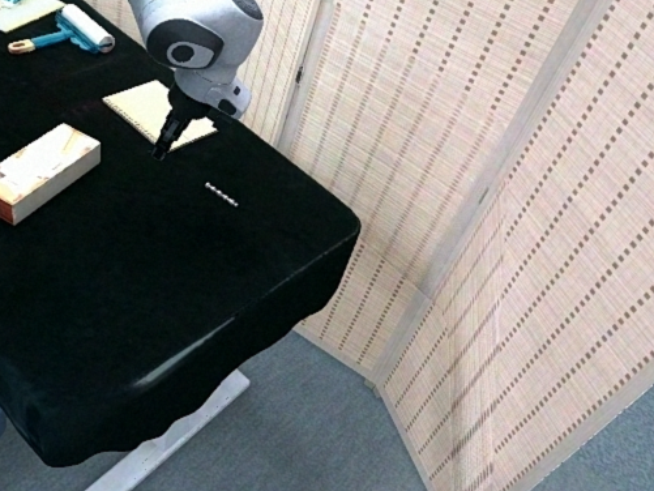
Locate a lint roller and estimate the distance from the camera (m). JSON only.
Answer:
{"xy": [67, 20], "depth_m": 1.457}

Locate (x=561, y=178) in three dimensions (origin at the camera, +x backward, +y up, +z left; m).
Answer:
(-1.180, 0.126, -0.440)

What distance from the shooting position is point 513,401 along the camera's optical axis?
1.359 meters

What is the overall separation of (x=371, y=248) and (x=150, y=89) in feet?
2.194

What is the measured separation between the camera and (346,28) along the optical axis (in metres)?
1.341

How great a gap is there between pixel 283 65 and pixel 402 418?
101.4 cm

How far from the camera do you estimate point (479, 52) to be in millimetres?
1224

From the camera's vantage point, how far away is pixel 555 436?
1.261 m

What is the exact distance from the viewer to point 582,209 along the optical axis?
1.144 metres

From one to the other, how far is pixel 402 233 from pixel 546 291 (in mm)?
407

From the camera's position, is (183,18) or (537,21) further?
(537,21)

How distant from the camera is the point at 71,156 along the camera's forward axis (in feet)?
3.680

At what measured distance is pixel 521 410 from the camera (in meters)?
1.341

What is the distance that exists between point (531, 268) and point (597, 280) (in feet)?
0.519

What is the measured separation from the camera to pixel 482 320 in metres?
1.425

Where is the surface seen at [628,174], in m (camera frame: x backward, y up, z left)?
(-1.052, 0.119, -0.502)

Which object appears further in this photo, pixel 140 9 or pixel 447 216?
pixel 447 216

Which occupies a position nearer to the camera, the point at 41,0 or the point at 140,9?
the point at 140,9
